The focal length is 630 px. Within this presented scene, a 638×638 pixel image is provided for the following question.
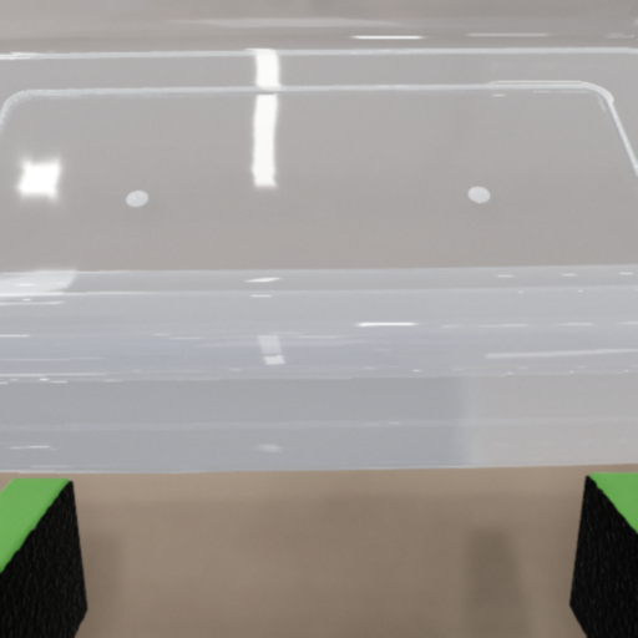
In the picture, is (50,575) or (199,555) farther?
(199,555)

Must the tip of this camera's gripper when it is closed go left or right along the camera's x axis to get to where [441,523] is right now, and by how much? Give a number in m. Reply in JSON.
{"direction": "right", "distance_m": 0.025}

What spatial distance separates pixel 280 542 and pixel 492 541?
0.046 meters

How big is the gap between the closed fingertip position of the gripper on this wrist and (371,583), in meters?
0.040

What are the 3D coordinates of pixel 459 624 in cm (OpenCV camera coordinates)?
(2.8, 6.2, 12.7)

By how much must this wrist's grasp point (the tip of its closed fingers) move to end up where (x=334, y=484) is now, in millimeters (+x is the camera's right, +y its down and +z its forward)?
(2, 6, 41)

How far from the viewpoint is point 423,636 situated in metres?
0.126

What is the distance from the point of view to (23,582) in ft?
0.244

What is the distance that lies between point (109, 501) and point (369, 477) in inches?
2.31

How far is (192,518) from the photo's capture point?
138mm

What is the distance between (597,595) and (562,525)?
0.179 feet

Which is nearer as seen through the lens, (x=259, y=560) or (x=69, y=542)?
(x=69, y=542)

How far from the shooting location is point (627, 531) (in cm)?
7.7

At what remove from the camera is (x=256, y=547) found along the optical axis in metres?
0.135

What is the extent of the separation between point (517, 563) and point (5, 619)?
10.1cm

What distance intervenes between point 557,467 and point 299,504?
60mm

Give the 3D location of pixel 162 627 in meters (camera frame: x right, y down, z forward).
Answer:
(-0.031, 0.062, 0.127)

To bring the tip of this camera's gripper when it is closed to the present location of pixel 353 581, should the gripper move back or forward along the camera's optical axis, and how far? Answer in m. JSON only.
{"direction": "forward", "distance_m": 0.030}

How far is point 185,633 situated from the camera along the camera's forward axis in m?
0.126

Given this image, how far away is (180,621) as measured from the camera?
0.127 metres

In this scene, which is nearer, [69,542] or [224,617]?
[69,542]

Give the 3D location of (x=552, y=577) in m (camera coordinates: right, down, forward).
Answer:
(0.049, 0.054, 0.131)

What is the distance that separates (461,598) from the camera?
5.09 inches

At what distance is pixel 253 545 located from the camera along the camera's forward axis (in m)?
0.135

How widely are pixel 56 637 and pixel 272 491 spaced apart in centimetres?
6.3
